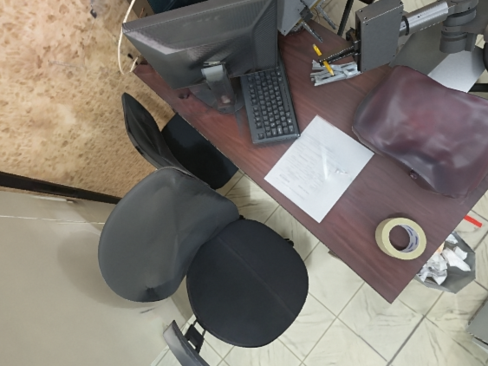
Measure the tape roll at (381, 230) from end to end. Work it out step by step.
Actual span ~ 10.9 cm
Edges: (400, 217), (400, 258)
Span in the image = 258 - 217 = 41 px
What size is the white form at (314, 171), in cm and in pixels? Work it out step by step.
Actual span ~ 28.3 cm
Edges: (291, 201), (345, 133)
Span in the image = sqrt((345 - 291)**2 + (201 - 133)**2) = 87 px
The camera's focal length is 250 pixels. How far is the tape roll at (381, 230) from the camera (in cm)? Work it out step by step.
Distance from the camera = focal length * actual span / span in the image = 250 * 10.9 / 41 = 66.5 cm
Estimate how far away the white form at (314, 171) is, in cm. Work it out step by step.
Distance from the camera = focal length * actual span / span in the image = 250 * 28.3 / 87 = 81.3 cm
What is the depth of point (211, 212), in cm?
98.7
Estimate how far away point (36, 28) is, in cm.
69.4
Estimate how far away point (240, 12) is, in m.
0.581
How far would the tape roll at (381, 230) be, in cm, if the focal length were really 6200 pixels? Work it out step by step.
Distance from the camera = focal length * actual span / span in the image = 6200 * 10.9 / 41 = 1648.3 cm
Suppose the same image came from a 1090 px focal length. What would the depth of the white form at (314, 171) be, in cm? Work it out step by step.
Distance from the camera = focal length * actual span / span in the image = 1090 * 28.3 / 87 = 354.6 cm
